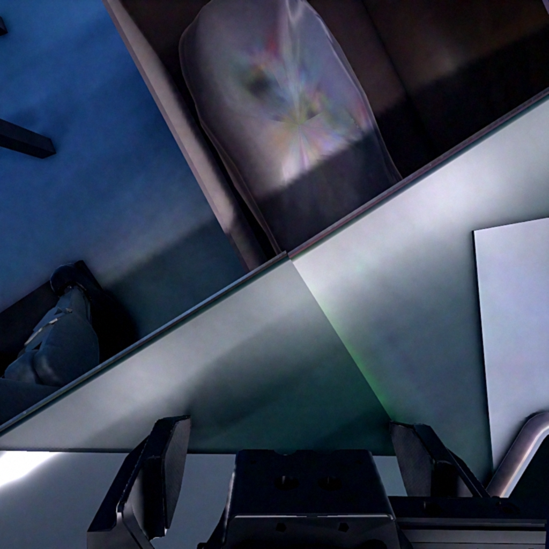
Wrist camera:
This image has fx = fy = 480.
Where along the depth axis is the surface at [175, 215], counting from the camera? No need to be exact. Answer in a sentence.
The distance between the lens and the surface at [175, 215] is 95 centimetres.

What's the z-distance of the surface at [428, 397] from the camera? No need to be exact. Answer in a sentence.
The surface at [428, 397] appears at a camera distance of 21 centimetres.

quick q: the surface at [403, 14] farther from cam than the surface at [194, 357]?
Yes

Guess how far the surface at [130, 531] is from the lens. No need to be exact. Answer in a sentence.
The surface at [130, 531] sits 13 centimetres from the camera.

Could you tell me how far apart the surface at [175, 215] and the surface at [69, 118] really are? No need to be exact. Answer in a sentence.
The distance of the surface at [175, 215] from the surface at [69, 118] is about 27 centimetres.

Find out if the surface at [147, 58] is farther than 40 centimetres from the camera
Yes

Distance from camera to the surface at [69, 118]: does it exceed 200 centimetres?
No

